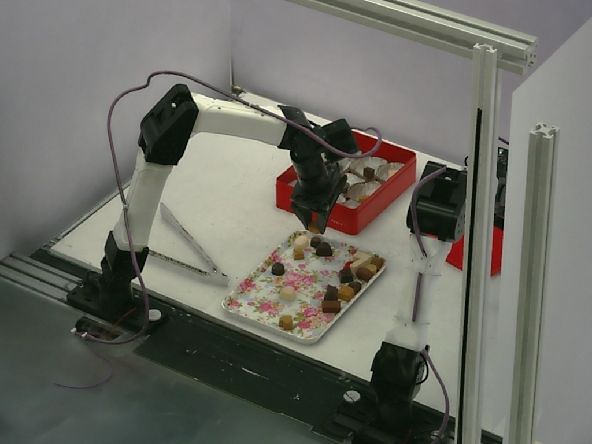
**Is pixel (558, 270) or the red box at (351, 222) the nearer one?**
Pixel (558, 270).

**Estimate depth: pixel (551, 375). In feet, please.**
9.9 ft.

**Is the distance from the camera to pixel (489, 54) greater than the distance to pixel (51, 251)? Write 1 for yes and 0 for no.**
0

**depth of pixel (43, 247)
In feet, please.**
12.6 ft.

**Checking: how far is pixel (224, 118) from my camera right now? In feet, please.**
11.3 ft.

